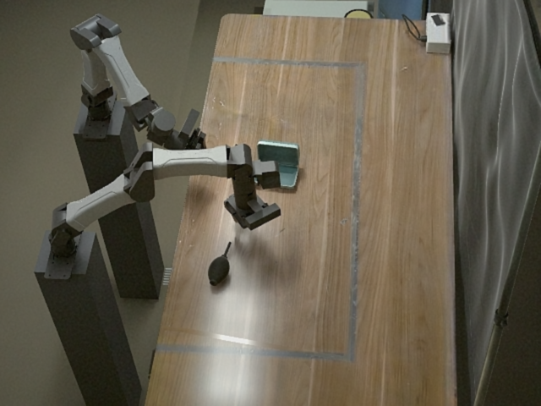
Operator: By how much does the camera's distance to the white power strip at x=442, y=30 exceed its distance to the black air blower at x=218, y=265?
Robot: 0.53 metres.
Operator: Would you say the point at x=388, y=40 lies more than 1.5 metres from where the camera is?
Robot: Yes.
Operator: Tell me the distance from the viewpoint to the point at x=7, y=325.
Robot: 3.66 metres.
Operator: Compared with the point at x=423, y=5, is the point at x=500, y=133 closer to the camera?
Robot: Yes.
Operator: Give the 3D distance separating the black air blower at x=218, y=265 and the point at x=7, y=325.
Robot: 1.33 metres.
Operator: the depth at the point at x=224, y=394?
Robot: 2.46 metres.
Operator: Estimate the distance from the camera to the point at x=393, y=384.
Robot: 2.46 metres.
